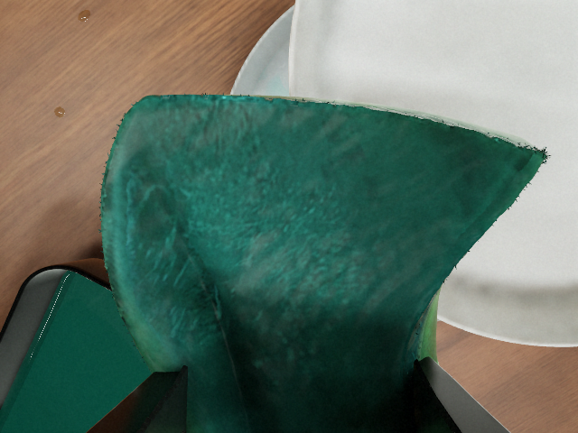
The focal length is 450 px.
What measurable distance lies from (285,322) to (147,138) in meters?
0.04

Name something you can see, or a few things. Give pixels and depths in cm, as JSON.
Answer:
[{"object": "green sponge", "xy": [278, 199], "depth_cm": 7.5}]

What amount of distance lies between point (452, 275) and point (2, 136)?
26.0 cm

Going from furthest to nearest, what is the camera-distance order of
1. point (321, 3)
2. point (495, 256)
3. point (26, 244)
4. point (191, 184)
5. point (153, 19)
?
point (26, 244)
point (153, 19)
point (495, 256)
point (321, 3)
point (191, 184)

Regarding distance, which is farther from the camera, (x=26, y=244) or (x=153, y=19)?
(x=26, y=244)

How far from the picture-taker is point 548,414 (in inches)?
11.67

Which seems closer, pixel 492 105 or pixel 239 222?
pixel 239 222

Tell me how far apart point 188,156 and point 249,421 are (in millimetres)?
49

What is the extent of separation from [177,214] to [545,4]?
145 mm

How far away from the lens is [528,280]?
0.17 metres

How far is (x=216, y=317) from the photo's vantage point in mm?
82

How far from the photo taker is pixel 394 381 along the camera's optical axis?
79 millimetres

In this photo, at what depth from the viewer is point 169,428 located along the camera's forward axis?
2.77 inches

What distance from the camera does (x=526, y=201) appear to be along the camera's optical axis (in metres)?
0.17

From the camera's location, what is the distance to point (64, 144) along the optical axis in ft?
0.88

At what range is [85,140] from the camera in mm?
267

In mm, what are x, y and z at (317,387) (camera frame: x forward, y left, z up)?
(80, -5, -30)

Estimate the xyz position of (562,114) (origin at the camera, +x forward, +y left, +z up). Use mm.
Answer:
(158, -95, 36)
